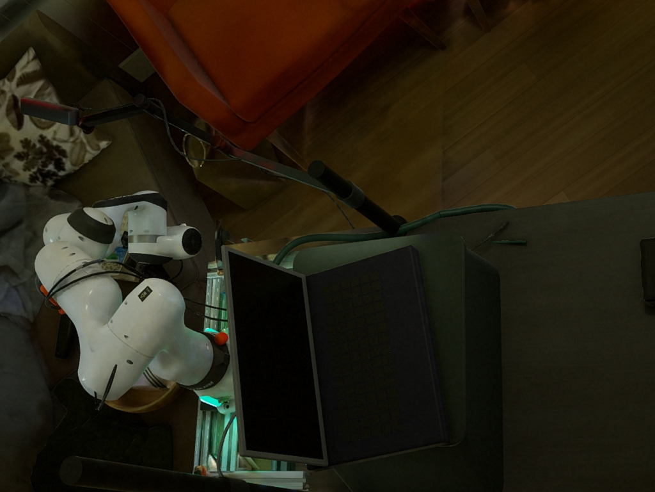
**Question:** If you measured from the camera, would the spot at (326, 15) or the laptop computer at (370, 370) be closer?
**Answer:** the laptop computer at (370, 370)

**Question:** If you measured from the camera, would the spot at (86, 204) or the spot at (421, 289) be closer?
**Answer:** the spot at (421, 289)

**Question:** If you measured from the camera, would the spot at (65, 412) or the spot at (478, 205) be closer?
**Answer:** the spot at (478, 205)

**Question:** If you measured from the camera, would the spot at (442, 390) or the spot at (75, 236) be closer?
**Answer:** the spot at (442, 390)

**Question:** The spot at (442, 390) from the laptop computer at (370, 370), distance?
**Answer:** around 0.4ft

